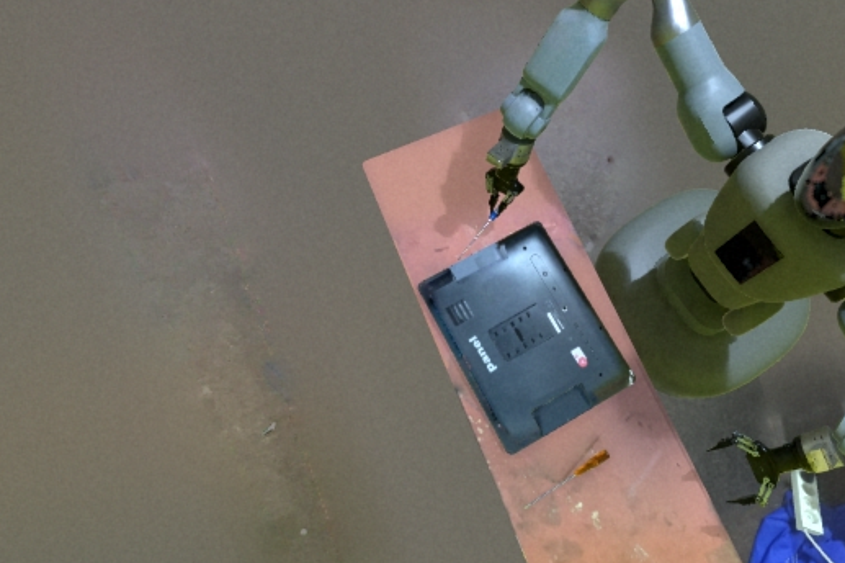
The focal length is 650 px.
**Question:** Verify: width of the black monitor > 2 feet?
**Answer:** No

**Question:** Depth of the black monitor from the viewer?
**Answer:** 4.9 feet

